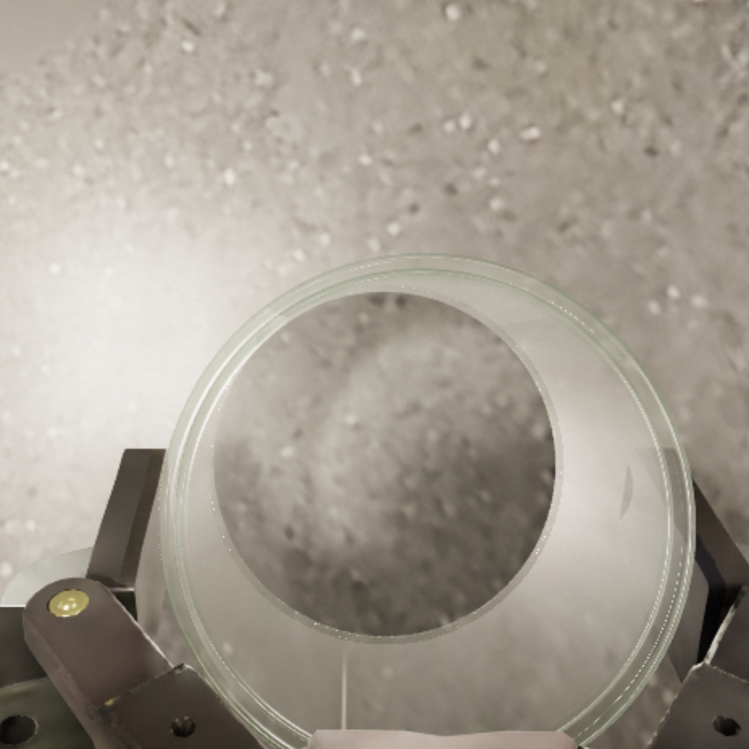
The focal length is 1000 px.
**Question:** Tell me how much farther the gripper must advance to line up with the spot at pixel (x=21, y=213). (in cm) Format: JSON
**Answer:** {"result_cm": 6}

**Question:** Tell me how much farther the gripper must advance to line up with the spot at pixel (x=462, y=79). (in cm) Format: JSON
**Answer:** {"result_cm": 8}

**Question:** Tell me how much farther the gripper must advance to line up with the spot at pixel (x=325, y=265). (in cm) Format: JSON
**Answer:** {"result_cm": 6}

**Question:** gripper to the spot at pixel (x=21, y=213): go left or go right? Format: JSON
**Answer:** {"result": "left"}

